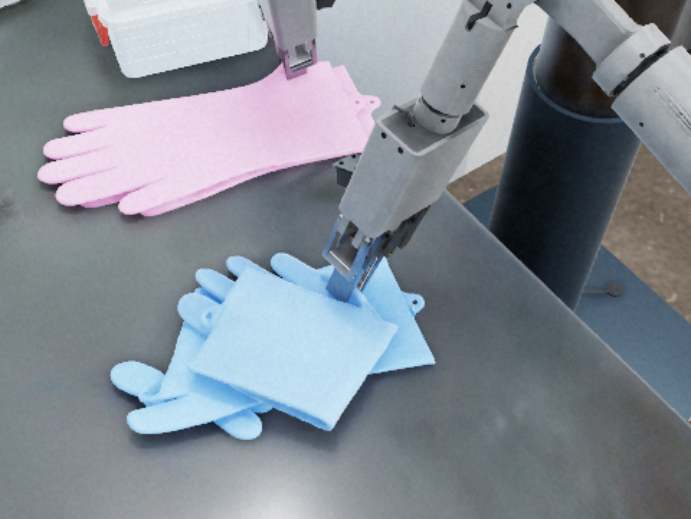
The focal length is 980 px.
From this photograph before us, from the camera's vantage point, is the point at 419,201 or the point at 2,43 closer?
the point at 419,201

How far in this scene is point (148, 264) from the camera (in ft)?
3.00

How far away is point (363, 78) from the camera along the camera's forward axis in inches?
65.81

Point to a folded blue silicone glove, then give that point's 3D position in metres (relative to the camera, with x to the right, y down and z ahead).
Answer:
(264, 345), at (-0.069, 0.072, 0.821)

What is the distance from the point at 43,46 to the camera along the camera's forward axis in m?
1.09

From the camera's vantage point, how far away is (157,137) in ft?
3.26

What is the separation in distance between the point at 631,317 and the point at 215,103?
88.3 centimetres

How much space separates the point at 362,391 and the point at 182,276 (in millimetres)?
204

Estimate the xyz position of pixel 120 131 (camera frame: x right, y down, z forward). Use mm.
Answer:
(-231, -131, 996)

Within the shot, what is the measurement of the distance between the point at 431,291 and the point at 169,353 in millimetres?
246

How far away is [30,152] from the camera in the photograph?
3.266 feet

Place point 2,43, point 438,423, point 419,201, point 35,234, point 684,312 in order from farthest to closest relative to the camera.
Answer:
1. point 684,312
2. point 2,43
3. point 35,234
4. point 438,423
5. point 419,201

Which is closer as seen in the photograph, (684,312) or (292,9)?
(292,9)

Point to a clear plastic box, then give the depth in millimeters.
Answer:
(200,33), 1048 millimeters

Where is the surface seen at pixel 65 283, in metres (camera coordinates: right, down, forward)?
(-0.259, 0.022, 0.898)

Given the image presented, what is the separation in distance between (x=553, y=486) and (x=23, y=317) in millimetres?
483

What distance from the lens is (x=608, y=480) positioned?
31.49 inches

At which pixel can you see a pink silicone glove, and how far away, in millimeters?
(206, 193), 963 millimeters

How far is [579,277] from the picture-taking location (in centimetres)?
133.7

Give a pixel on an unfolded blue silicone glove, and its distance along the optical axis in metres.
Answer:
[179,384], 0.809 metres

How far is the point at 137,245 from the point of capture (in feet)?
3.04
